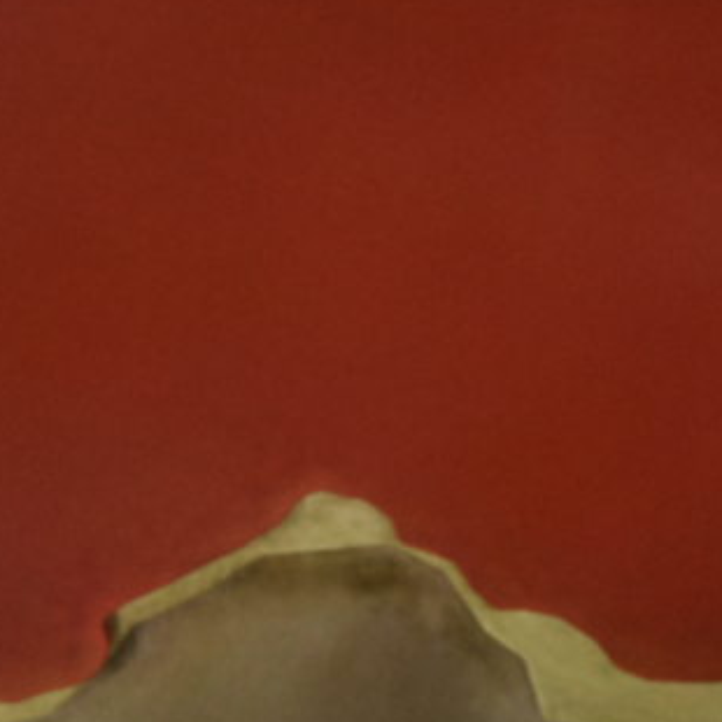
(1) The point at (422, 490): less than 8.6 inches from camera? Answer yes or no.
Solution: yes
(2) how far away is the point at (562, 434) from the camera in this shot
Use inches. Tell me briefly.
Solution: The depth is 4 inches.
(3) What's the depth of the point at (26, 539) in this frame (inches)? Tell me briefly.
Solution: It's about 4 inches away.
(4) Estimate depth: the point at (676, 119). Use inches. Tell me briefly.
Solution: About 3 inches.
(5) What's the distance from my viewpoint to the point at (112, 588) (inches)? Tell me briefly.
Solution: I'd estimate 4 inches.
